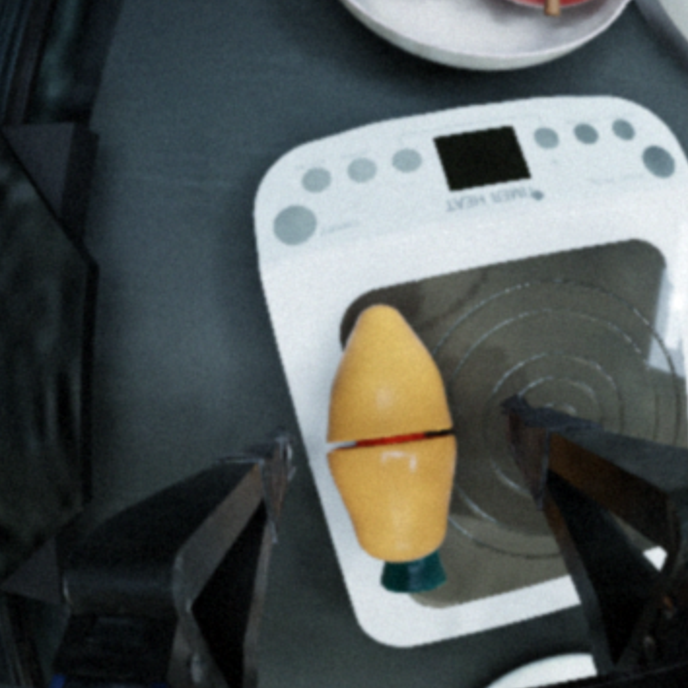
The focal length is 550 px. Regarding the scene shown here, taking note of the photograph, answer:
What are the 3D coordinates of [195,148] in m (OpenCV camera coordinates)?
(-0.057, -0.075, 0.199)

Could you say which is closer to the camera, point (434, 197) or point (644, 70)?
point (434, 197)

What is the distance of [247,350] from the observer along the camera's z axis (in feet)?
0.676

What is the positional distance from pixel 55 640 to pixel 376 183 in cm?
25.9

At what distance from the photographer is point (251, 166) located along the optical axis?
7.82 inches

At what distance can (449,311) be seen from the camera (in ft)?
0.548

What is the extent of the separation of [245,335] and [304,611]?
4.69 inches

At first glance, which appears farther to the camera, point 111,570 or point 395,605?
point 395,605

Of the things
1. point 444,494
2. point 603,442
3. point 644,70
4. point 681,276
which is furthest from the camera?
point 644,70

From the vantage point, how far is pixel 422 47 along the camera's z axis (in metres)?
0.162

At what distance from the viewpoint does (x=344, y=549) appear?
177 millimetres

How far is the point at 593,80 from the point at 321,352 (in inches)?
6.02

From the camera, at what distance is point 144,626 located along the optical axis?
0.070 m

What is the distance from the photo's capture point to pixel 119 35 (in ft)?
0.632

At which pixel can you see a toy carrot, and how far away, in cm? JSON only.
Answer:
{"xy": [379, 482], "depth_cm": 13.6}

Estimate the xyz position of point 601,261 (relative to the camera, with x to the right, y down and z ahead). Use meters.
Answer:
(0.082, -0.028, 0.163)

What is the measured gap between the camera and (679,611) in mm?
67

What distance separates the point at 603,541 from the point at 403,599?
0.091m
